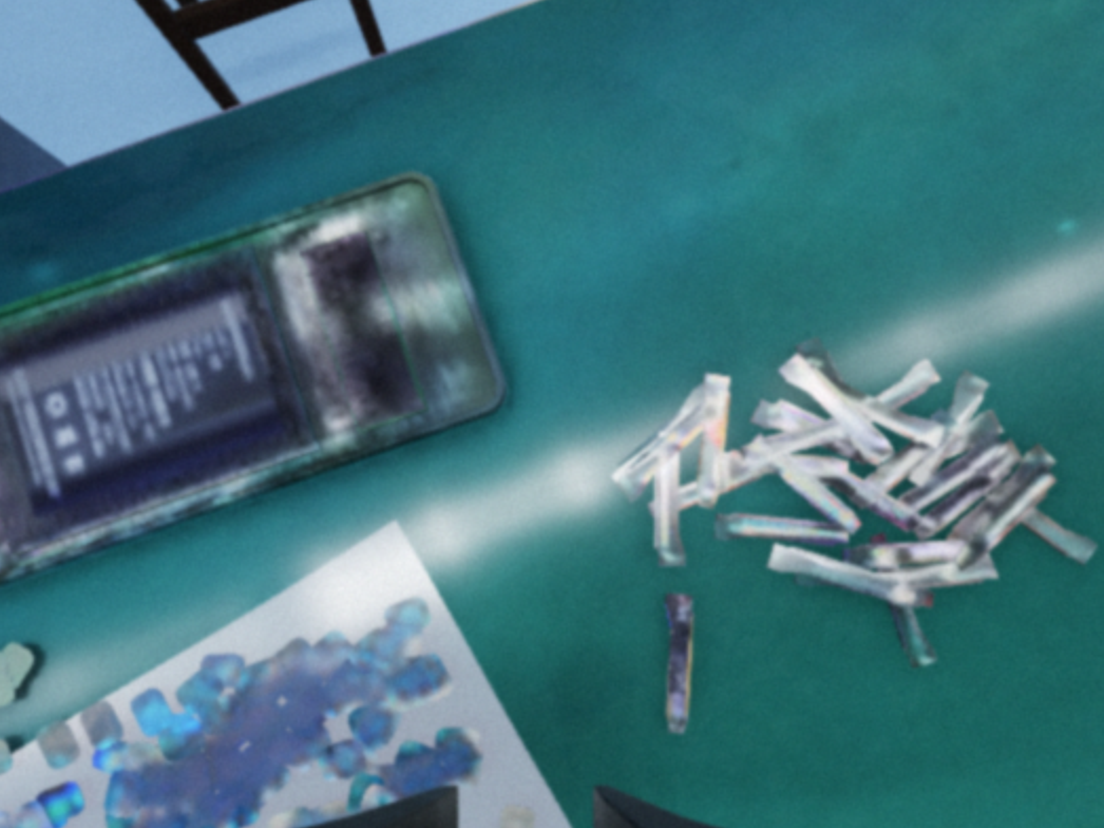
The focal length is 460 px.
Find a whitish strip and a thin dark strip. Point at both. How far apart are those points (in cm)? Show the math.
Whitish strip: at (767, 410), depth: about 13.2 cm
Thin dark strip: at (680, 600), depth: about 12.9 cm
Gap across the image: about 5.9 cm
Depth gap = 13.2 - 12.9 = 0.3 cm
Distance = sqrt(gap across the image^2 + depth gap^2) = sqrt(5.9^2 + 0.3^2) = 5.9 cm
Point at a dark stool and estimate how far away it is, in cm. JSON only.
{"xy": [239, 7], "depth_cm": 74.5}
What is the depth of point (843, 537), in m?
0.131
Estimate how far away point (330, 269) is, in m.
0.128
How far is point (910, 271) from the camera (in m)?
0.137
